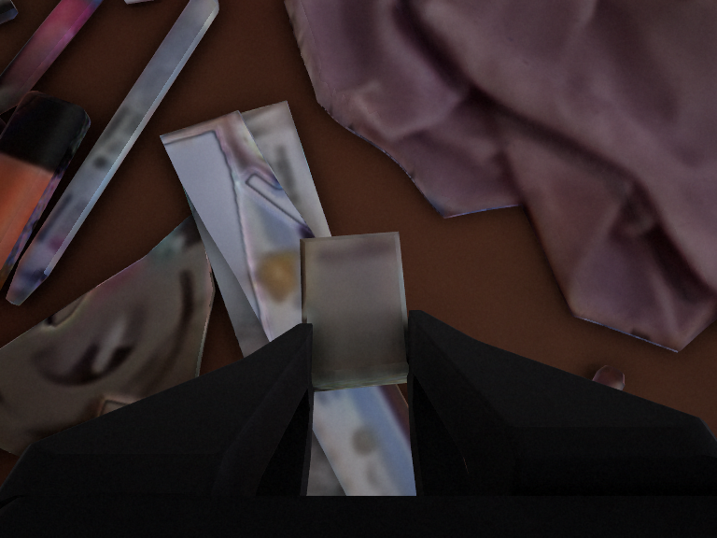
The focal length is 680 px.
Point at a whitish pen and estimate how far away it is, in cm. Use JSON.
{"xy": [55, 232], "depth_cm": 23.5}
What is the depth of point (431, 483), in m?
0.112
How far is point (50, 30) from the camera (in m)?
0.257
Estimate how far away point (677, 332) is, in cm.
23.4
